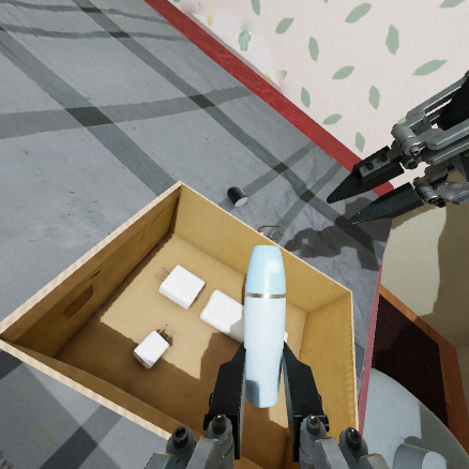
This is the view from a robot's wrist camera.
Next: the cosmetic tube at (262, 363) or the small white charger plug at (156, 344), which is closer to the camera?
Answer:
the cosmetic tube
